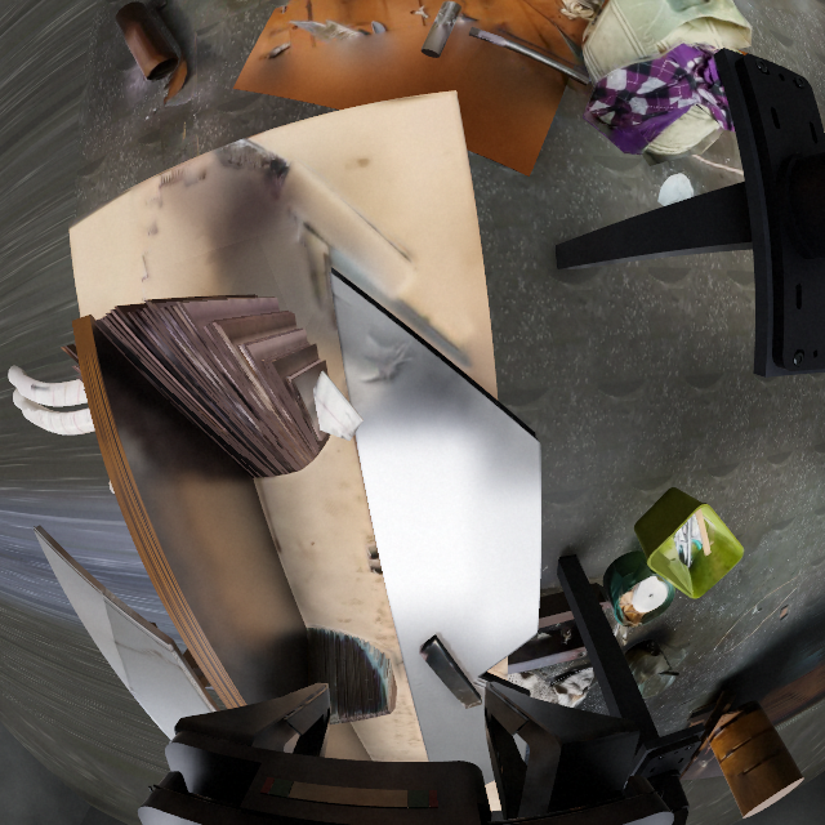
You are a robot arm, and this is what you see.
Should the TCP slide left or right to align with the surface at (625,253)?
Pretty sure it's right.
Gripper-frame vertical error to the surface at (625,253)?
The gripper's vertical error to the surface at (625,253), expressed in its own frame, is 31.2 cm up.
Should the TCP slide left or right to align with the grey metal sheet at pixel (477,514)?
Pretty sure it's right.
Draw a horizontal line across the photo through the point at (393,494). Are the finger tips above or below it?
The finger tips appear below the point at (393,494) in the photo.
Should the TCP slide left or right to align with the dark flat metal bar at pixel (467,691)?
Pretty sure it's right.
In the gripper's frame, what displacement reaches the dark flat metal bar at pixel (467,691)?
It's 4.1 cm right, 7.4 cm down and 12.2 cm forward.
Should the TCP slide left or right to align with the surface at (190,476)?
Pretty sure it's left.
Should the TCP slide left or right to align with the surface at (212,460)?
Pretty sure it's left.
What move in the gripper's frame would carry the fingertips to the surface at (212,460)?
Using the gripper's own axes, the move from the fingertips to the surface at (212,460) is 9.6 cm left, 9.5 cm up and 4.0 cm forward.
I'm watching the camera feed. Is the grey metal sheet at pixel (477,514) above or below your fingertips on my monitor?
The grey metal sheet at pixel (477,514) appears above the fingertips in the image.
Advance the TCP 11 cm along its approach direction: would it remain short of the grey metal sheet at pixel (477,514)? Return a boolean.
False
